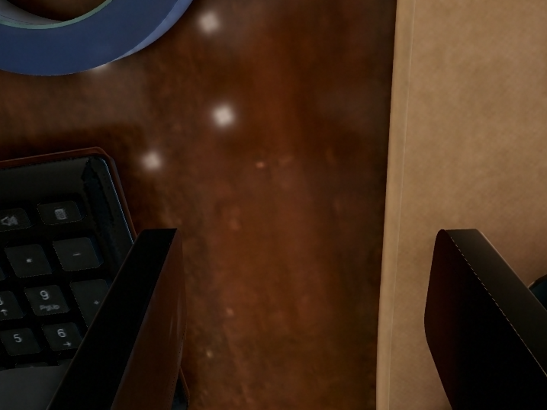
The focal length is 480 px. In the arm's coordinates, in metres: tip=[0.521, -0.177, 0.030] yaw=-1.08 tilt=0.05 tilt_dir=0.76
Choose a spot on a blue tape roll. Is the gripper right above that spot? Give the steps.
Blue tape roll: pixel (22, 44)
Where the gripper would land: (290, 124)
Gap right in the image ≈ -0.085 m
Gap up in the image ≈ 0.033 m
Image right, in the arm's axes = (cos(yaw), sin(yaw)) = (cos(-1.08), sin(-1.08)) = (0.471, -0.882)
Image up, in the arm's axes = (-sin(yaw), cos(yaw)) = (0.882, 0.471)
Move = gap right × image right + gap up × image up = -0.085 × (0.471, -0.882) + 0.033 × (0.882, 0.471) = (-0.011, 0.091) m
New position = tip + move = (0.521, -0.177) + (-0.011, 0.091) = (0.510, -0.086) m
Distance to move = √((-0.011)² + 0.091²) = 0.092 m
Lined up (within 0.02 m)? 0.092 ≥ 0.02, so no
